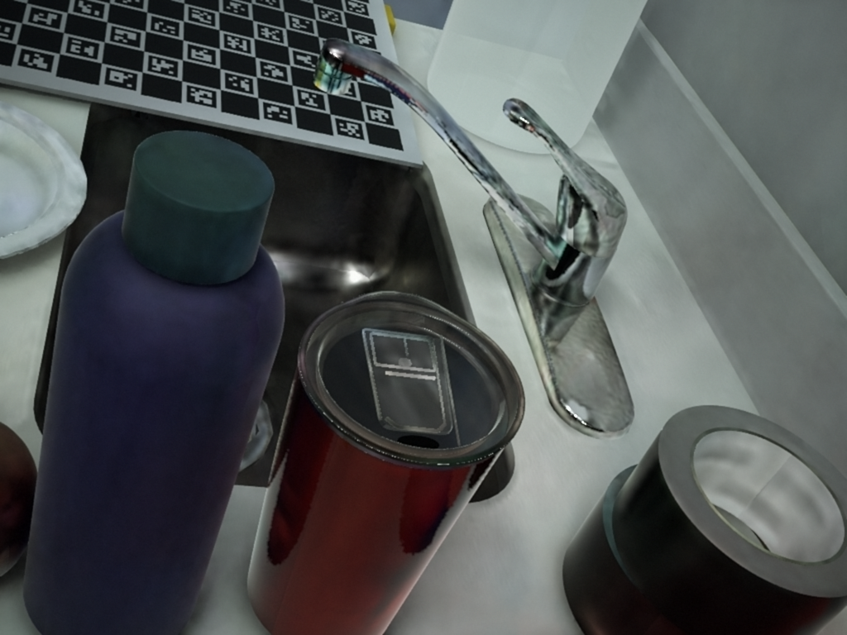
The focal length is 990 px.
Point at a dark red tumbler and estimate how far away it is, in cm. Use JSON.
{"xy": [331, 490], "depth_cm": 36.3}
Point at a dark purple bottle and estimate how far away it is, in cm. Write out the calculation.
Position in the image: (169, 425)
Edges: (50, 374), (261, 401)
Span in the image = sqrt((261 - 50)^2 + (401 - 374)^2) = 213 px
Physical span: about 7.0 cm
Depth = focal length * physical span / span in the image = 990 * 7.0 / 213 = 32.5 cm
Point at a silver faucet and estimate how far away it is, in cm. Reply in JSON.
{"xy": [557, 274], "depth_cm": 67.6}
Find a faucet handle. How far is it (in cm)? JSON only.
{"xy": [591, 210], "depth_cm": 63.2}
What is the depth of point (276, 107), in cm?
78.7
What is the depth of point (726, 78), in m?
0.81
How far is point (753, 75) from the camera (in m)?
0.78
